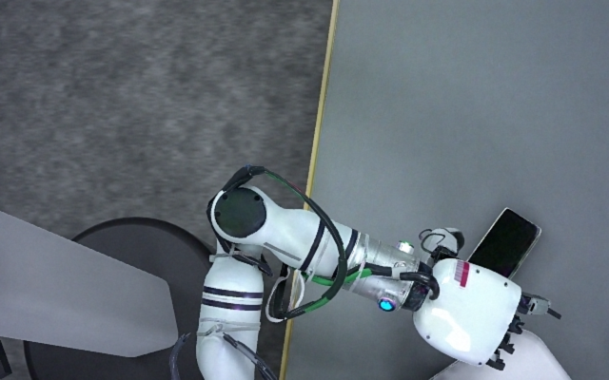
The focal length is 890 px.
Please identify which of the spot at pixel x=397, y=81 and the spot at pixel x=20, y=85 is nearest the camera.
Answer:
For the spot at pixel x=397, y=81 versus the spot at pixel x=20, y=85, closer to the camera is the spot at pixel x=397, y=81.
Please identify which of the spot at pixel x=189, y=25 and the spot at pixel x=520, y=135 is nearest the camera.
Answer:
For the spot at pixel x=189, y=25 versus the spot at pixel x=520, y=135, closer to the camera is the spot at pixel x=520, y=135.
I want to know how far the spot at pixel x=51, y=106 is from the spot at pixel x=20, y=85. In metres, please.
Answer:
Going straight from the spot at pixel x=51, y=106 to the spot at pixel x=20, y=85 covers 0.11 m.
What's the distance between the spot at pixel x=397, y=81 and the spot at pixel x=263, y=341, in metres?
Answer:
In the real scene, the spot at pixel x=397, y=81 and the spot at pixel x=263, y=341 are separated by 0.90 m, point to point.
Checking: how far is the spot at pixel x=267, y=17 from my camera right now, in metres?
Answer:
In camera coordinates, the spot at pixel x=267, y=17 has a depth of 2.10 m.
How much is the distance from the spot at pixel x=520, y=135 to the spot at pixel x=189, y=25, in metres?
Answer:
The estimated distance from the spot at pixel x=189, y=25 to the spot at pixel x=520, y=135 is 1.20 m.
The spot at pixel x=51, y=106 is how far from the camera, in metres?
Answer:
In this image, the depth of the spot at pixel x=51, y=106 is roughly 2.16 m.
Give me the depth of the spot at pixel x=263, y=341. In metres, please.
Answer:
From the lens, the spot at pixel x=263, y=341 is about 1.92 m away.
